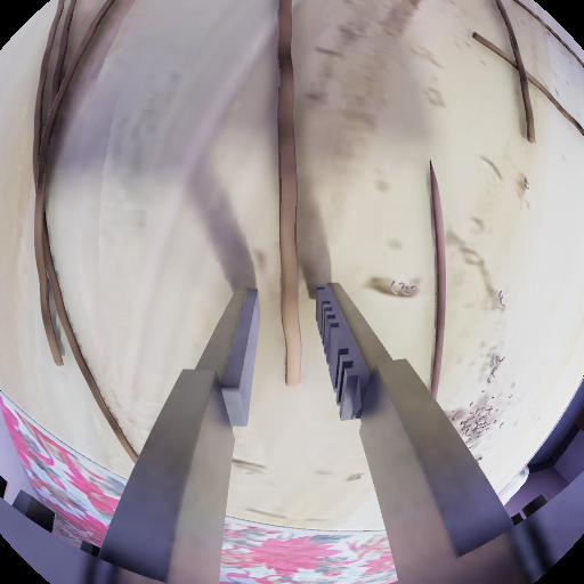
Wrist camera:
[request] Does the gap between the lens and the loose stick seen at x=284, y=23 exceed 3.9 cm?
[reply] yep
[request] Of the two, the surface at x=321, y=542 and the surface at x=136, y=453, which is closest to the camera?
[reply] surface at x=136, y=453
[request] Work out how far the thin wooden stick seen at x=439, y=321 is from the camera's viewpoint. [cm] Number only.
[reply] 9.0
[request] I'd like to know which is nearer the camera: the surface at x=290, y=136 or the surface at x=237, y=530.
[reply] surface at x=290, y=136
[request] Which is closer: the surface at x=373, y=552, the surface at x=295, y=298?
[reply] surface at x=295, y=298
